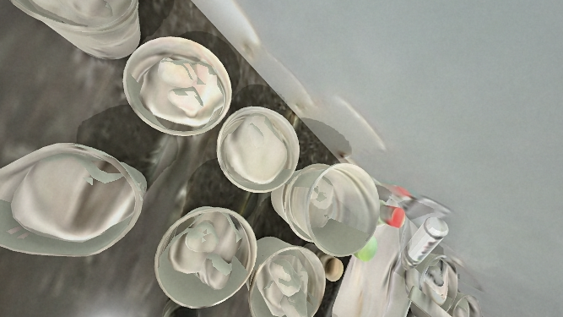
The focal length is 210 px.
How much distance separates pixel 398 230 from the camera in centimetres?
22.6

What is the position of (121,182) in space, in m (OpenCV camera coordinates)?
(-0.090, 0.013, 0.117)

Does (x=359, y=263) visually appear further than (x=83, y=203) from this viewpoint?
Yes

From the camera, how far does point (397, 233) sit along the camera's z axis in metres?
0.225

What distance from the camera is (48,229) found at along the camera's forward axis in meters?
0.103

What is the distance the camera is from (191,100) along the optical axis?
0.408 ft

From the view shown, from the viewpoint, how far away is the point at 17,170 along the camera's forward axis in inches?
3.93

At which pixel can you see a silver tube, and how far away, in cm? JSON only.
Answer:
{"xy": [432, 231], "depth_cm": 17.6}

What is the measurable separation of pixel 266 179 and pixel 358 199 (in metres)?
0.072

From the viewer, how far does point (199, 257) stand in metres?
0.128

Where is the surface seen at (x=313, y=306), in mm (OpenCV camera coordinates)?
(24, 111, 160)

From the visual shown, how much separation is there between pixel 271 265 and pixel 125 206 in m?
0.099

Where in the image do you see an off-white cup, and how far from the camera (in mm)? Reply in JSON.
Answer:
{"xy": [264, 135], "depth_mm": 149}

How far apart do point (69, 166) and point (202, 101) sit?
0.248 ft

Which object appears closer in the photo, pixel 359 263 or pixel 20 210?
pixel 20 210

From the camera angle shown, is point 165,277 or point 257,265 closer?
point 165,277

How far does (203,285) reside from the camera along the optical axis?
144 millimetres

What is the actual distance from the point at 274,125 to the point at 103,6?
121mm

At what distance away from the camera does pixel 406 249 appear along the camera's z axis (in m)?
0.213
